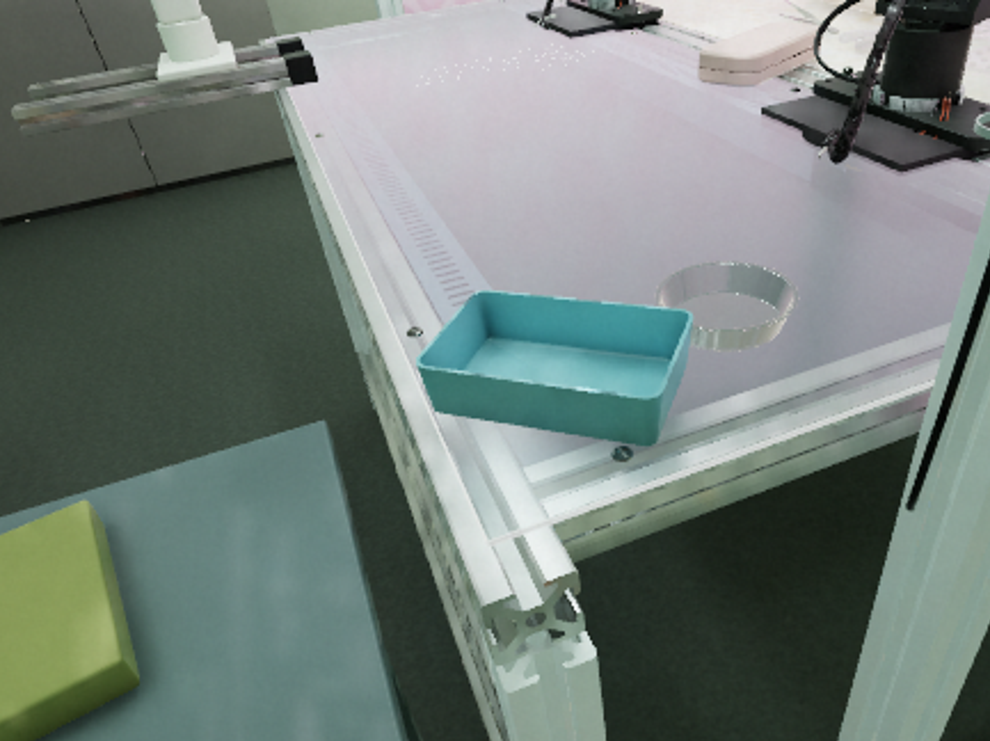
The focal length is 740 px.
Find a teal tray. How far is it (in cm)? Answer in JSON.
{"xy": [488, 378], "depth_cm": 33.5}
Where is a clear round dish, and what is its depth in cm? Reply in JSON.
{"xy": [737, 296], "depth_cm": 42.7}
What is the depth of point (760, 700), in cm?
104.2
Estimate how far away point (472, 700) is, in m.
1.083
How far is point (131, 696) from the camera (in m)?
0.388
